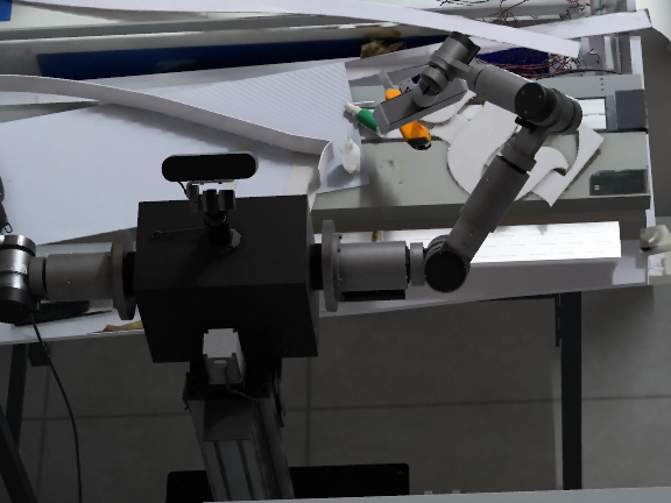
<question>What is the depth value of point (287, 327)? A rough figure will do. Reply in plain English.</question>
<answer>The z-distance from the camera to point (287, 327) is 4.1 m.</answer>
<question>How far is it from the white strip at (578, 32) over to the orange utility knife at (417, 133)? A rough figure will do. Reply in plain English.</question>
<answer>From the white strip at (578, 32) to the orange utility knife at (417, 133) it is 0.5 m.</answer>
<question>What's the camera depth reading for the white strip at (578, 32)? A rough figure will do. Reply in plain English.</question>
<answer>Measured from the camera, the white strip at (578, 32) is 4.8 m away.</answer>
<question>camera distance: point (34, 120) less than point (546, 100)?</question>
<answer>no</answer>
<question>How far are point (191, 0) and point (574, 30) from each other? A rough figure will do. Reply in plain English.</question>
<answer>Measured point to point, point (191, 0) and point (574, 30) are 0.8 m apart.</answer>
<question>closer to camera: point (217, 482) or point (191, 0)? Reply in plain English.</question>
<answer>Between point (217, 482) and point (191, 0), the one more in the foreground is point (217, 482).</answer>
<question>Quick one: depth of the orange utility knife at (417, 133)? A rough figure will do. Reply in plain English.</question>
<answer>The camera is separated from the orange utility knife at (417, 133) by 4.5 m.</answer>
